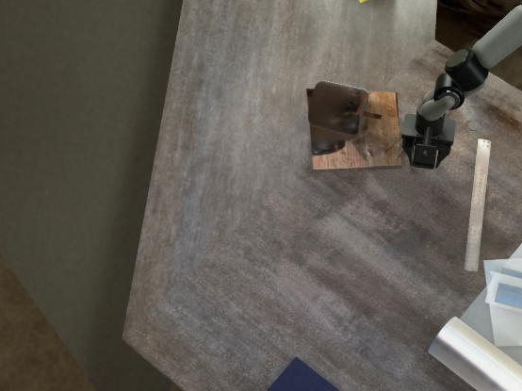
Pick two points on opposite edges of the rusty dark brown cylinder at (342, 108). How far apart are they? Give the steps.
Actual size ≈ 15.3 cm
Edges: (310, 101), (381, 117)
Size in pixels = √((381 - 310)² + (117 - 101)²) = 73 px
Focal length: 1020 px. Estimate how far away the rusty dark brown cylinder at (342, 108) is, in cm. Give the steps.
Distance from the camera = focal length × actual size / size in pixels = 1020 × 15.3 / 73 = 213.8 cm
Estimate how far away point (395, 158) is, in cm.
213.0
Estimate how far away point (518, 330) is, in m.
1.93
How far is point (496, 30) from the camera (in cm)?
187.0
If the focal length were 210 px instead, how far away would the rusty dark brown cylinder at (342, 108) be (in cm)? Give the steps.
Distance from the camera = focal length × actual size / size in pixels = 210 × 15.3 / 73 = 44.0 cm
